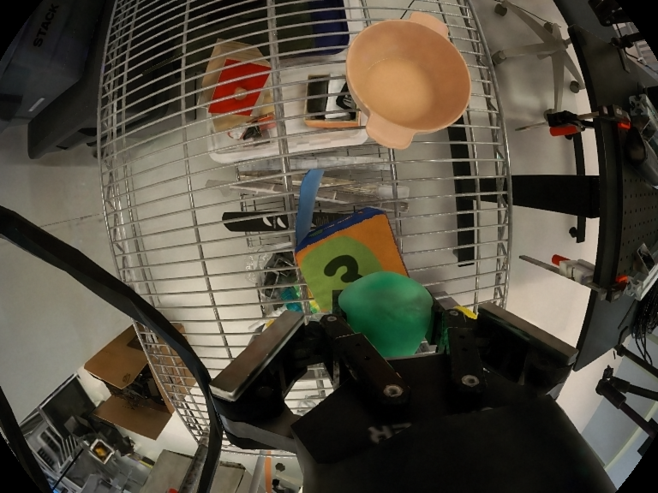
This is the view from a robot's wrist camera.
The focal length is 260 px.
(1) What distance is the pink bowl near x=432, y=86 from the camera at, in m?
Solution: 0.230 metres.
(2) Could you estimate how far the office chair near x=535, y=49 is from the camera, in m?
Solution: 0.649 metres.
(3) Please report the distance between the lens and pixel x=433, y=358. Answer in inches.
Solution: 3.5 inches.
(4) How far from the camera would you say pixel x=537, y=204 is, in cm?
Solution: 47.1 centimetres.
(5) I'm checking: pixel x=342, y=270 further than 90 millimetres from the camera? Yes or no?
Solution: Yes.
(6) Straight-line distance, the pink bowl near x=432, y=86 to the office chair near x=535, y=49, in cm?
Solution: 114.9 centimetres.
